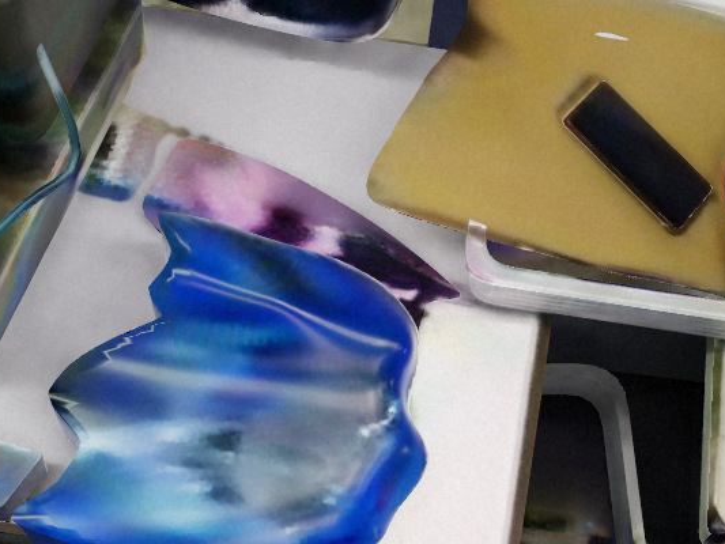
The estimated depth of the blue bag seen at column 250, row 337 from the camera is 5 ft.
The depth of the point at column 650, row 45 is 6 ft.
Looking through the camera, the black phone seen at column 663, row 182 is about 5 ft away.
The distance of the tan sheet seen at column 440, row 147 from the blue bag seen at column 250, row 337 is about 1 ft.
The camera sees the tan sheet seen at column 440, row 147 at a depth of 5 ft.
